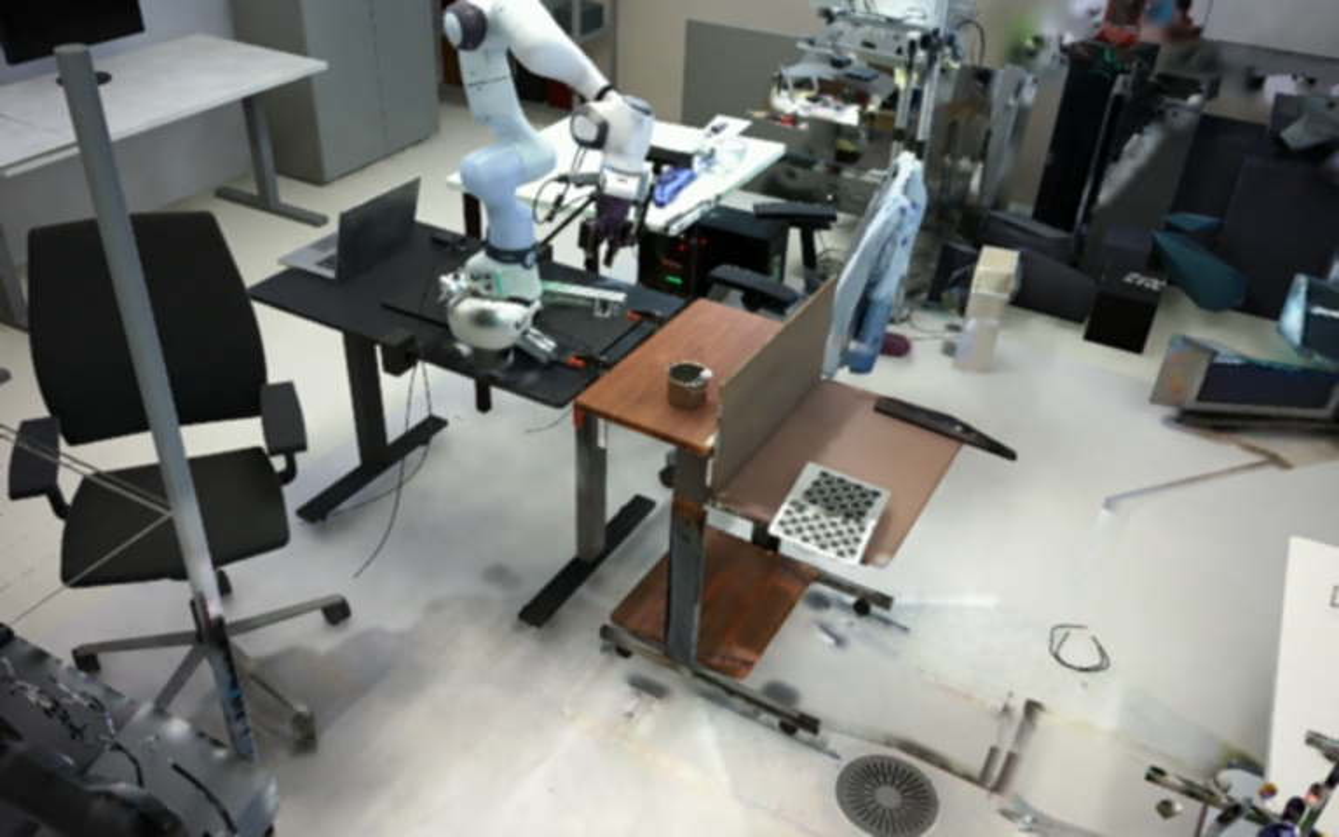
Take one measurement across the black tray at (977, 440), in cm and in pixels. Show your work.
True span ≈ 35.2 cm
Opposite edges: (875, 399), (1014, 450)
Span in the image = √((1014 − 875)² + (450 − 399)²) = 148 px
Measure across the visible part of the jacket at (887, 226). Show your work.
True span ≈ 62.8 cm
Opposite edges: (845, 360), (910, 153)
Span in the image = √((910 − 845)² + (360 − 153)²) = 217 px
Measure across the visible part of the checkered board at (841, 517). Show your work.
True span ≈ 19.4 cm
Opposite edges: (788, 496), (873, 530)
Span in the image = √((873 − 788)² + (530 − 496)²) = 92 px
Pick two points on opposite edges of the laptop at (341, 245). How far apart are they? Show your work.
True span ≈ 37.2 cm
Opposite edges: (295, 270), (416, 205)
Span in the image = √((416 − 295)² + (270 − 205)²) = 137 px
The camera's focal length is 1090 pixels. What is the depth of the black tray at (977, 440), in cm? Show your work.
Depth = focal length × true span ÷ span in the image = 1090 × 35.2 ÷ 148 = 259.2 cm
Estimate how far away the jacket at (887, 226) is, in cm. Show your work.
Depth = focal length × true span ÷ span in the image = 1090 × 62.8 ÷ 217 = 315.4 cm
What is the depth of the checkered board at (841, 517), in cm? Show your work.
Depth = focal length × true span ÷ span in the image = 1090 × 19.4 ÷ 92 = 229.8 cm
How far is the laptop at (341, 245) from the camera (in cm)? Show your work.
Depth = focal length × true span ÷ span in the image = 1090 × 37.2 ÷ 137 = 296.0 cm
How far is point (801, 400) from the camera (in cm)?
271.1
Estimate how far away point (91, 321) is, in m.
2.445
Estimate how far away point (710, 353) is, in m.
2.637
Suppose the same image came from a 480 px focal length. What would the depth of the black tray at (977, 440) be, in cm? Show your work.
Depth = focal length × true span ÷ span in the image = 480 × 35.2 ÷ 148 = 114.2 cm
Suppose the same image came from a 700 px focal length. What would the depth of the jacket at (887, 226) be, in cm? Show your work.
Depth = focal length × true span ÷ span in the image = 700 × 62.8 ÷ 217 = 202.6 cm
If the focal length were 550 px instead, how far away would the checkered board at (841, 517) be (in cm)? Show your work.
Depth = focal length × true span ÷ span in the image = 550 × 19.4 ÷ 92 = 116.0 cm
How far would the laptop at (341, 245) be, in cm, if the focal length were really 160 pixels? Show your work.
Depth = focal length × true span ÷ span in the image = 160 × 37.2 ÷ 137 = 43.4 cm
